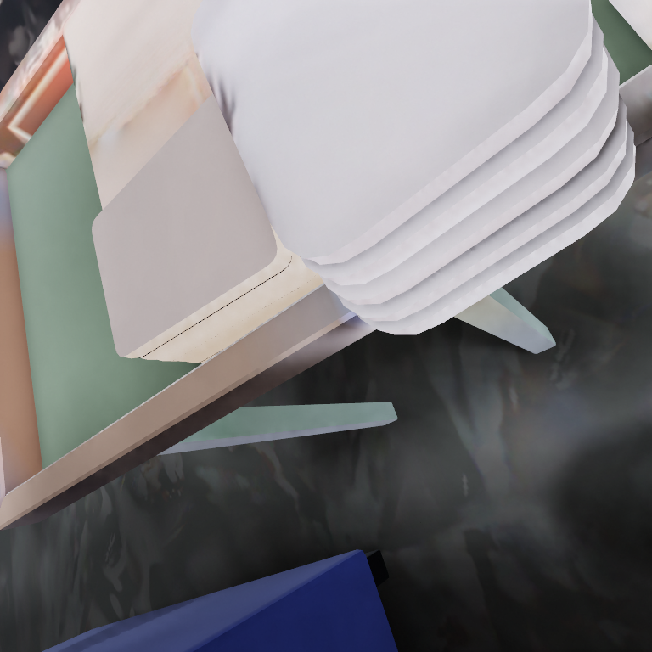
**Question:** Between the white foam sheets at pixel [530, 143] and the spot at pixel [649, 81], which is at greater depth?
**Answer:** The spot at pixel [649, 81].

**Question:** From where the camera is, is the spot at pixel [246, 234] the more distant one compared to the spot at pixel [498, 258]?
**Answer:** Yes.

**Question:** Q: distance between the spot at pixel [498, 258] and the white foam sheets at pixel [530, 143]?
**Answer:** Approx. 3.8 centimeters.

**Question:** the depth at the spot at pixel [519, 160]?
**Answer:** Approx. 12.7 centimeters.

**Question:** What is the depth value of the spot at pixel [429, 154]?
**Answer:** Approx. 13.0 centimeters.

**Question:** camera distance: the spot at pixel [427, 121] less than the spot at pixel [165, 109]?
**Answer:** Yes.

